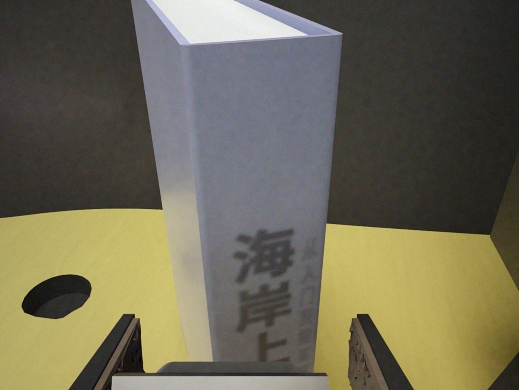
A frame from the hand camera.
Straight-line range from the fingertips to the spot at pixel x=142, y=72: 6.3 inches.
Right now, the spot at pixel x=506, y=228 is 6.2 inches from the gripper tips.
To line the gripper up with the spot at pixel x=500, y=246, it should move 5.3 inches to the right and 0.3 inches up.
The approach-axis offset between the TCP and the spot at pixel x=500, y=246 is 3.2 inches.
